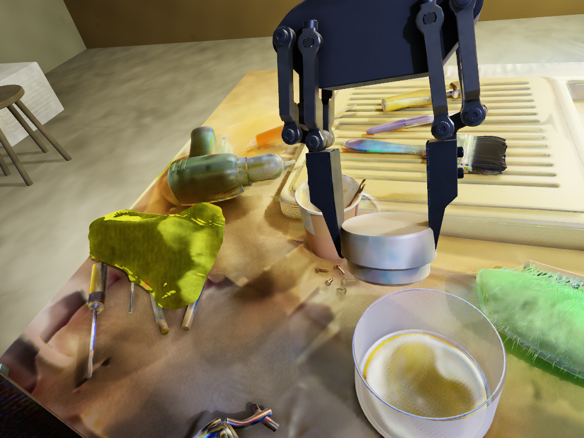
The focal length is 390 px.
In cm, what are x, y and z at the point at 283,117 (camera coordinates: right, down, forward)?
(-0.4, -5.0, 19.1)

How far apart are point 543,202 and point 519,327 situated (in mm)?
174

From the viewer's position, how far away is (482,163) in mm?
478

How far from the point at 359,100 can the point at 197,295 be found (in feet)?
1.48

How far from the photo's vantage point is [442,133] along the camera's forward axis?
0.558ft

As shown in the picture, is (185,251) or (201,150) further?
(201,150)

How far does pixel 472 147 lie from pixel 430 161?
1.228 ft

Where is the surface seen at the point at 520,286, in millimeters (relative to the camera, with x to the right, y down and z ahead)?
(204, 60, 347)

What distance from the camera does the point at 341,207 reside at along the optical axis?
0.705 ft

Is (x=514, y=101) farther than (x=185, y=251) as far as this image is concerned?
Yes

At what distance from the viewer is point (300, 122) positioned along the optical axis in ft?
0.70

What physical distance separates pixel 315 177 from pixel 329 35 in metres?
0.07

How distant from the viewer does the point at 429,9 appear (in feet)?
0.52

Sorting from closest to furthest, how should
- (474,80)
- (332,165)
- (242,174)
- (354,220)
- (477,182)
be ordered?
(474,80) → (332,165) → (354,220) → (477,182) → (242,174)

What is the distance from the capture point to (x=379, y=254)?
0.609ft

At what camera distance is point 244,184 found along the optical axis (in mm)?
561

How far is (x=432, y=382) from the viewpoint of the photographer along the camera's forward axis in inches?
13.44
